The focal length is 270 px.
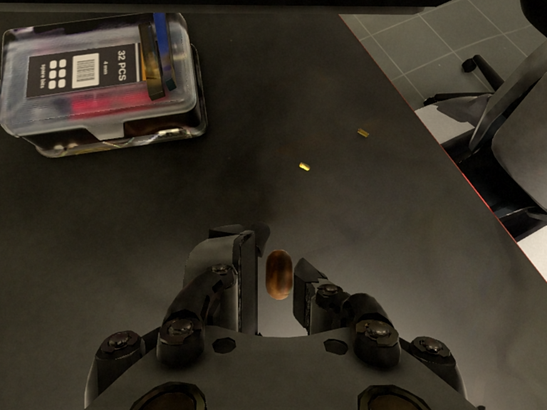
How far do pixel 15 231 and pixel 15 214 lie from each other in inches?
0.65

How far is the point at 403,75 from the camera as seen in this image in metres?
1.28

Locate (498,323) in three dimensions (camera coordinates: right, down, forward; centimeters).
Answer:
(18.3, 9.6, 21.6)

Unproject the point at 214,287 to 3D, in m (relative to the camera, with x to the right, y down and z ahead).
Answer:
(-0.018, 0.025, 0.082)

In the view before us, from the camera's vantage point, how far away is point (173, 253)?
0.23 meters

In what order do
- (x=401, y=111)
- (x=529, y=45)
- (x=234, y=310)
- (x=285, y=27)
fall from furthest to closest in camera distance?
1. (x=529, y=45)
2. (x=285, y=27)
3. (x=401, y=111)
4. (x=234, y=310)

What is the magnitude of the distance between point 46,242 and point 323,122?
282 millimetres

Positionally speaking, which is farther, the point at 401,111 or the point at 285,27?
the point at 285,27

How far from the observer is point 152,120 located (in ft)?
0.78

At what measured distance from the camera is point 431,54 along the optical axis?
132.2 centimetres

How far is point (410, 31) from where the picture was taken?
136.8 cm

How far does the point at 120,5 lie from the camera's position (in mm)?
31

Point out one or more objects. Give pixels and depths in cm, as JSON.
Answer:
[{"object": "small brown capsule", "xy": [280, 265], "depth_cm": 13.6}]

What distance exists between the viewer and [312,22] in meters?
0.32

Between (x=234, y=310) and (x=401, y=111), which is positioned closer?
(x=234, y=310)

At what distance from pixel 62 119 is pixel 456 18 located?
6.143 ft

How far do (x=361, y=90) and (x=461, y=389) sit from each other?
0.29 metres

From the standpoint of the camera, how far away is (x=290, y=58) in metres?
0.30
